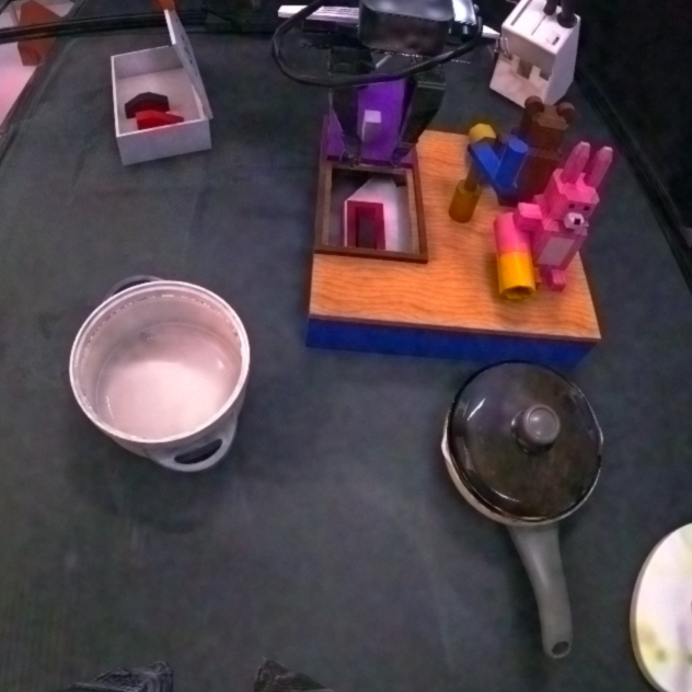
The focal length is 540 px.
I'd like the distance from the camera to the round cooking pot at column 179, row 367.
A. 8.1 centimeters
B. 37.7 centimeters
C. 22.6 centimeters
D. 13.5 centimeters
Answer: B
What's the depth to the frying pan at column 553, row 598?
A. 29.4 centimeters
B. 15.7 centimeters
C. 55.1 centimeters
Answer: A
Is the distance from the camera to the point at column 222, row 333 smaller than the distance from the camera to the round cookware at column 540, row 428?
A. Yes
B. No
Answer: B
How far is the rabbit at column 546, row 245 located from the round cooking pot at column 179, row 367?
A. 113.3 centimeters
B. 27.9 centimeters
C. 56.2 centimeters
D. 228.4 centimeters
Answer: B
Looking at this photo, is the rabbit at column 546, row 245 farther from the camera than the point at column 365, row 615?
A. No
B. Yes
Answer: B
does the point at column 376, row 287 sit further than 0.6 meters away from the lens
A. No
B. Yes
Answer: A
